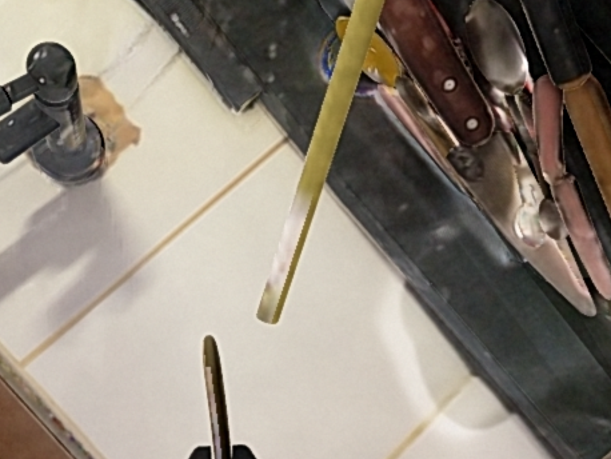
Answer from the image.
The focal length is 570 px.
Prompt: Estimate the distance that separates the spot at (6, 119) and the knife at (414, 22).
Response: 25.6 cm.

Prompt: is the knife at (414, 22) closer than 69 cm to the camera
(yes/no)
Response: Yes.

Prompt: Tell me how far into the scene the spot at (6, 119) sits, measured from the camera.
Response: 33.9 cm.

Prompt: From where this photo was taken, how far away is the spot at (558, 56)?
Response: 35.3 cm.

